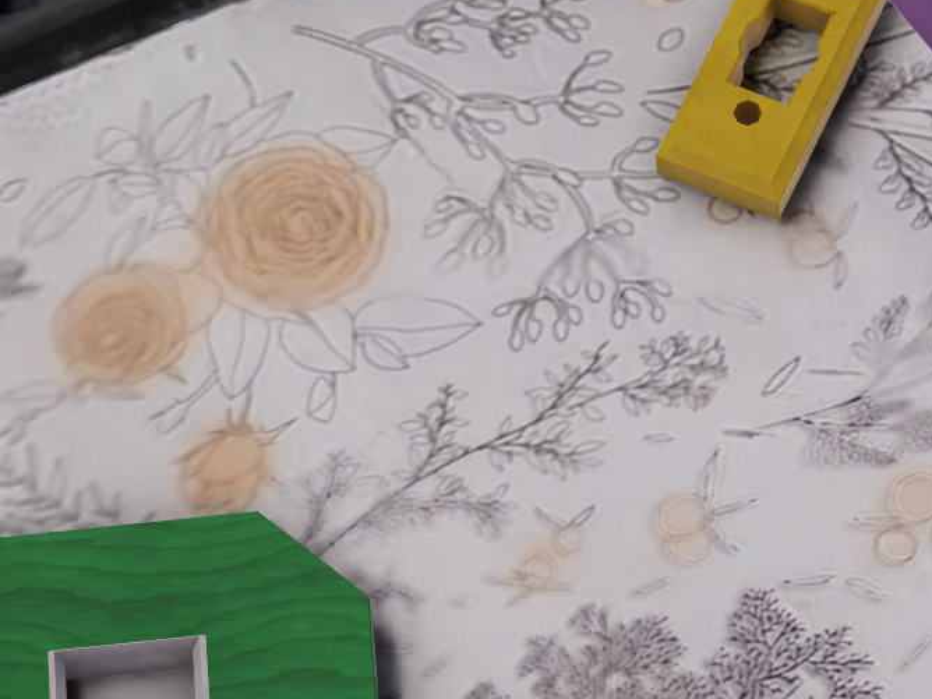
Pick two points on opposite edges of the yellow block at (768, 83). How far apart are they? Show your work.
True size ≈ 2.9 cm
Opposite edges: (707, 53), (830, 114)
Apparent size = √((830 − 707)² + (114 − 53)²) = 137 px
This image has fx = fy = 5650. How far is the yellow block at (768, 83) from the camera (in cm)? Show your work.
Depth = focal length × true size / apparent size = 5650 × 2.9 / 137 = 119.6 cm
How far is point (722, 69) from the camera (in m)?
1.18
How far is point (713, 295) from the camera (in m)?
1.17
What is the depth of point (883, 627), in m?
1.13
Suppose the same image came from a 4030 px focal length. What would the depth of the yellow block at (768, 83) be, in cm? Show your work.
Depth = focal length × true size / apparent size = 4030 × 2.9 / 137 = 85.3 cm
